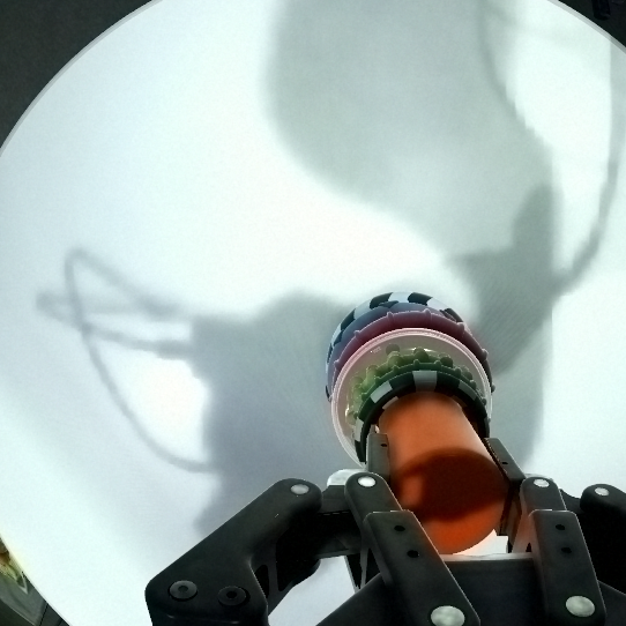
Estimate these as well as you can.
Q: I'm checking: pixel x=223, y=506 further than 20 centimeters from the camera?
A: Yes.
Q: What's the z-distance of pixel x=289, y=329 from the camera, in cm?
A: About 33.0 centimeters.
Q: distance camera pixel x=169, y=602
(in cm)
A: Maybe 6.5 centimeters.
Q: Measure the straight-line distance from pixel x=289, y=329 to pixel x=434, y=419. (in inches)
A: Close to 7.7 inches.
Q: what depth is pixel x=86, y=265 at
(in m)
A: I'd estimate 0.342 meters.
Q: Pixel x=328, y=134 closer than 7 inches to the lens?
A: No.
